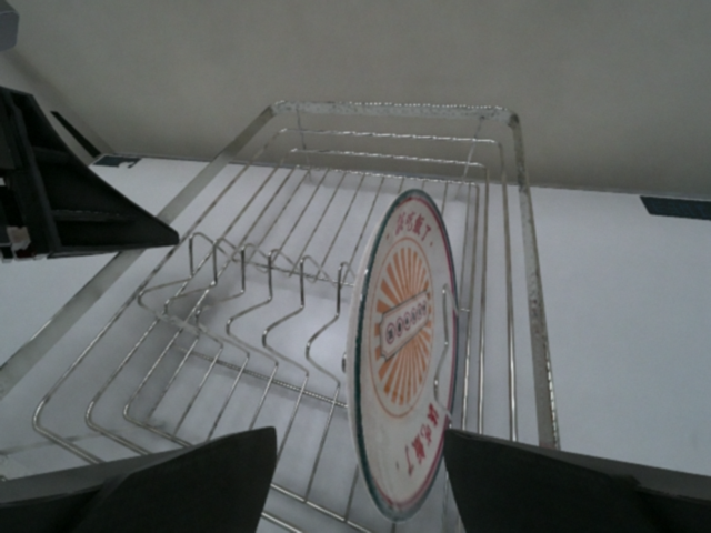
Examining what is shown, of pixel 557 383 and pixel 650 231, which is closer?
pixel 557 383

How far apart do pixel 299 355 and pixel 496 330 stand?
0.20 meters

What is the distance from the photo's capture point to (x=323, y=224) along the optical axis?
35.2 cm

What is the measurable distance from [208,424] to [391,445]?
0.19 m

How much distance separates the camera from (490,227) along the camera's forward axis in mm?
319

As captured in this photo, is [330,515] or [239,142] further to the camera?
[239,142]

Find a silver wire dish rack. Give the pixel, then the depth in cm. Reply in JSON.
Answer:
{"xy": [10, 465], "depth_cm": 12.6}

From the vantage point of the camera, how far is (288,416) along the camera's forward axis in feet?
0.72

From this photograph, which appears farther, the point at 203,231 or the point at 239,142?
the point at 203,231

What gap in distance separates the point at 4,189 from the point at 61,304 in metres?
0.24

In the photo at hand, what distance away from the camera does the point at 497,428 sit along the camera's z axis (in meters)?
0.20

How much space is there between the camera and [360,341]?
0.08 metres

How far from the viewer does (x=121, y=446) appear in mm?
220

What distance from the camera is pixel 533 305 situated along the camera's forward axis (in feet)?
0.47

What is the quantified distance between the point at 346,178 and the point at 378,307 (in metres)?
0.33

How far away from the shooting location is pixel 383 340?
0.422 ft

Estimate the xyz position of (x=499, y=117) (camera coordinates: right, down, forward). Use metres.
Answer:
(0.162, -0.168, 0.271)

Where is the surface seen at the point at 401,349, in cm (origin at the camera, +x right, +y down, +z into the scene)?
(2.8, 5.1, 14.8)
